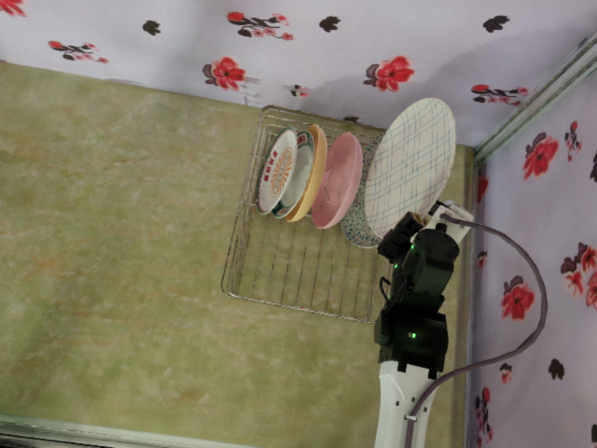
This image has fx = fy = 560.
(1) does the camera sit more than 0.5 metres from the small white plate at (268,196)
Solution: Yes.
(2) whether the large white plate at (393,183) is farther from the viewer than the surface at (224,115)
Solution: No.
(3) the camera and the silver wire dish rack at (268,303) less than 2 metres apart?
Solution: Yes.
